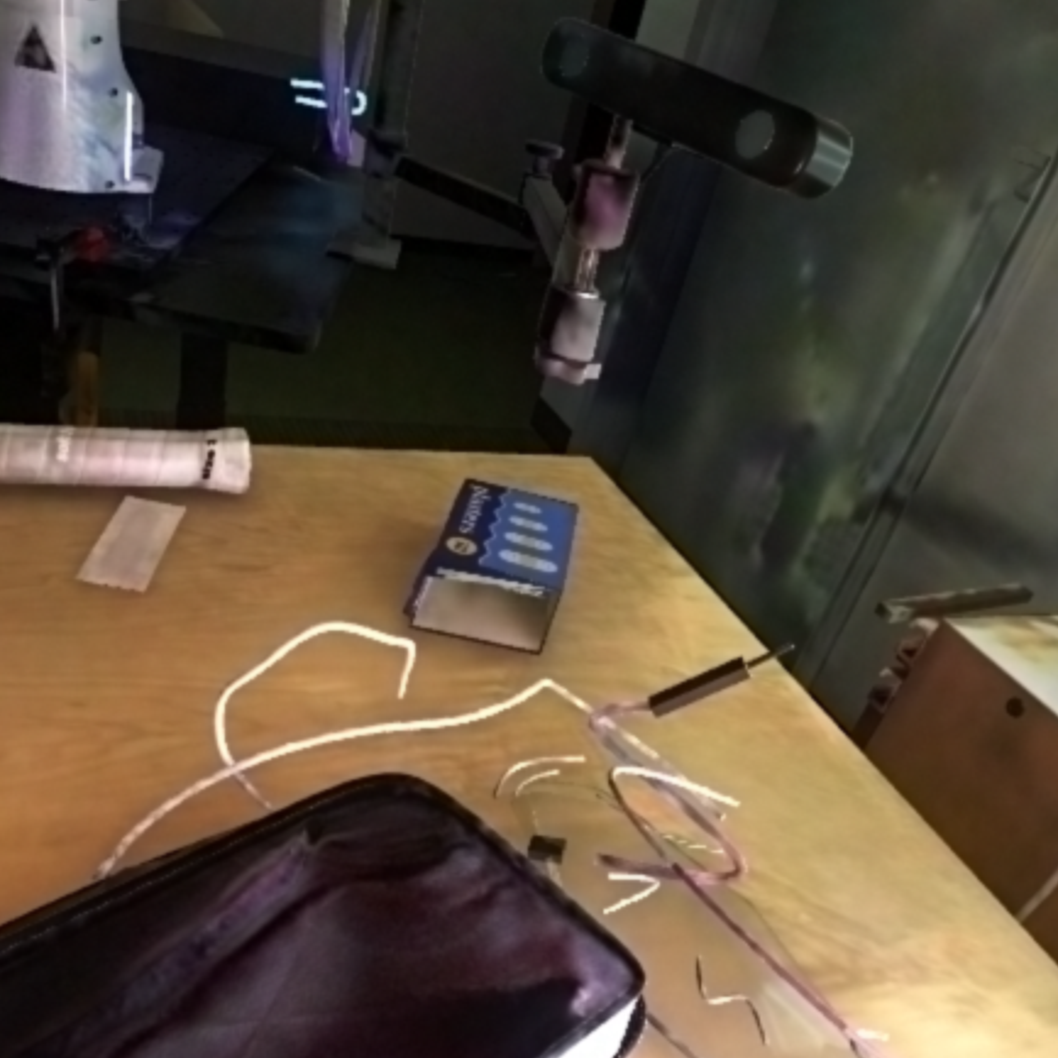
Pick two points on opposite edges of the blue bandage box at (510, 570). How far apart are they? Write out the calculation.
Actual size ~ 7.1 cm
Edge pixels: (432, 551), (563, 583)
Size in pixels = sqrt((563 - 432)**2 + (583 - 551)**2) = 135 px
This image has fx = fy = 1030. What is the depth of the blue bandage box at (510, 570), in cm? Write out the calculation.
Depth = focal length * actual size / size in pixels = 1030 * 7.1 / 135 = 54.2 cm
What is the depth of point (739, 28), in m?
2.057
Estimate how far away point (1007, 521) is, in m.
1.466
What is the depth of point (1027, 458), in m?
1.434
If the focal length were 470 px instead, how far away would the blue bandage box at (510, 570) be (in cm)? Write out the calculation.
Depth = focal length * actual size / size in pixels = 470 * 7.1 / 135 = 24.7 cm
